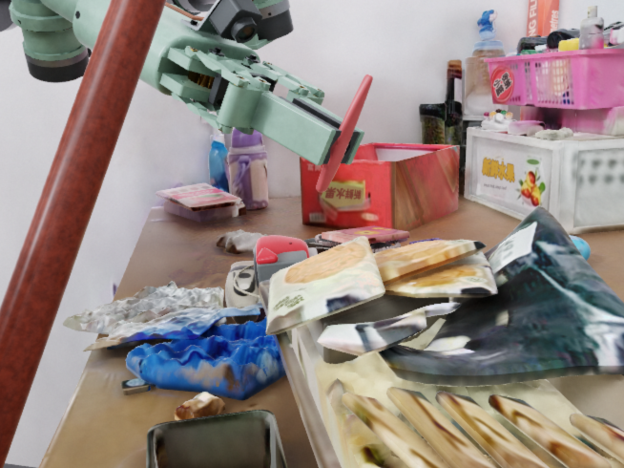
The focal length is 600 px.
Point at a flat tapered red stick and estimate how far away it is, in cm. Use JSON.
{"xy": [356, 103], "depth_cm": 34.4}
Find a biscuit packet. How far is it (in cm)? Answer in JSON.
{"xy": [305, 281], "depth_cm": 45.9}
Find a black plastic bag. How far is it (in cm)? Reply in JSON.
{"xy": [570, 318], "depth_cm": 38.1}
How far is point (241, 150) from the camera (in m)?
1.227
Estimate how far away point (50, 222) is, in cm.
24.5
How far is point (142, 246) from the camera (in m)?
1.009
